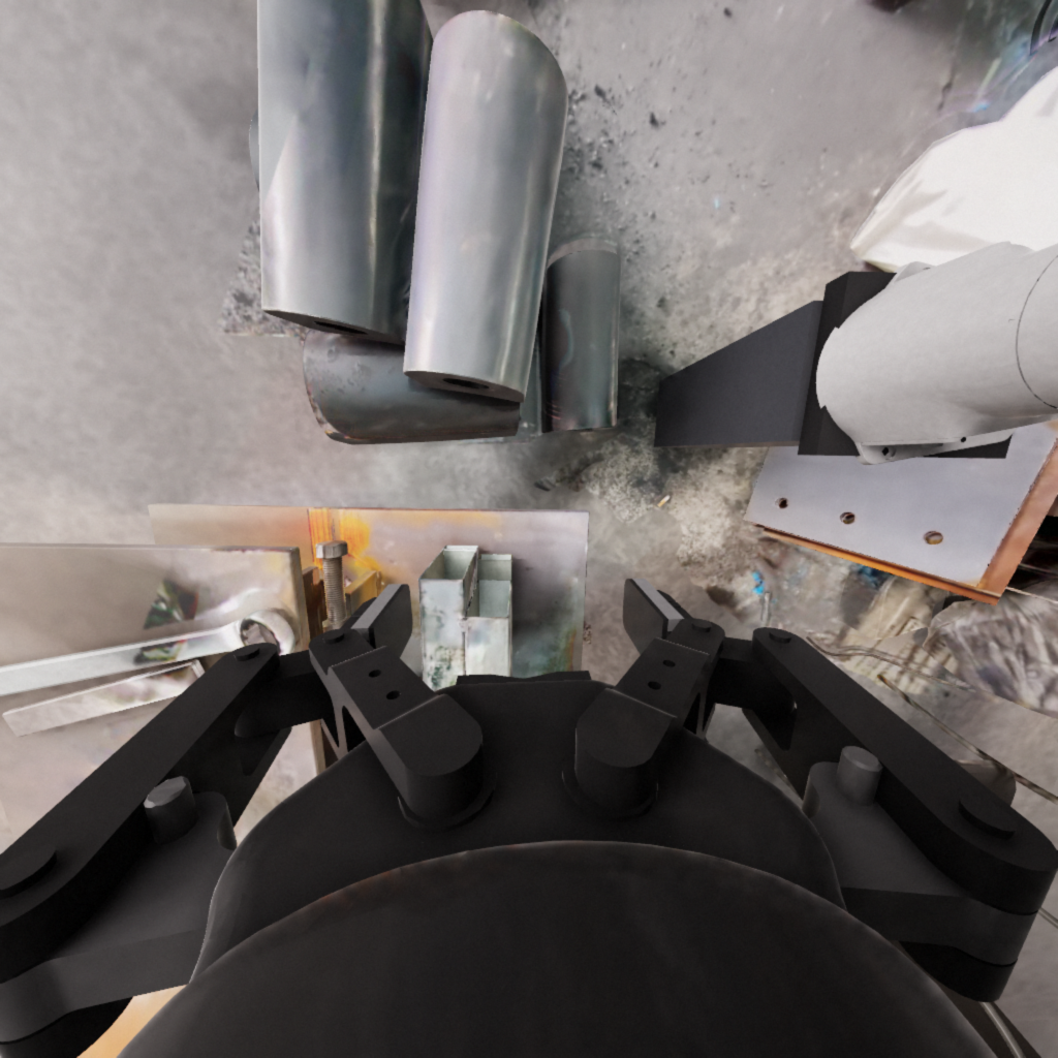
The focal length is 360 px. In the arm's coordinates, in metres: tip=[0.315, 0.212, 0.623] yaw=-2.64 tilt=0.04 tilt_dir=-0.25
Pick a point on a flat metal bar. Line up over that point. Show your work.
Flat metal bar: at (95, 707)
Where the gripper would land: (521, 479)
Error right in the picture ≈ -0.303 m
Error up in the picture ≈ -0.116 m
Picture right, in the arm's axes = (cos(yaw), sin(yaw)) = (cos(-2.64), sin(-2.64)) = (-0.877, -0.481)
Picture up, in the arm's axes = (-sin(yaw), cos(yaw)) = (0.481, -0.877)
Move = error right × picture right + error up × picture up = -0.303 × (-0.877, -0.481) + (-0.116) × (0.481, -0.877) = (0.210, 0.247) m
New position = tip + move = (0.315, 0.212) + (0.210, 0.247) = (0.525, 0.459) m
Distance to move = √(0.210² + 0.247²) = 0.324 m
Already lined up (within 0.02 m)? 0.324 ≥ 0.02, so no
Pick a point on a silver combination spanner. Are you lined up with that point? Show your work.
Silver combination spanner: at (25, 680)
Where the gripper would land: (521, 479)
Error right in the picture ≈ -0.345 m
Error up in the picture ≈ -0.093 m
Picture right, in the arm's axes = (cos(yaw), sin(yaw)) = (cos(-2.64), sin(-2.64)) = (-0.877, -0.481)
Picture up, in the arm's axes = (-sin(yaw), cos(yaw)) = (0.481, -0.877)
Move = error right × picture right + error up × picture up = -0.345 × (-0.877, -0.481) + (-0.093) × (0.481, -0.877) = (0.258, 0.248) m
New position = tip + move = (0.315, 0.212) + (0.258, 0.248) = (0.573, 0.460) m
Distance to move = √(0.258² + 0.248²) = 0.358 m
Lined up (within 0.02 m)? 0.358 ≥ 0.02, so no
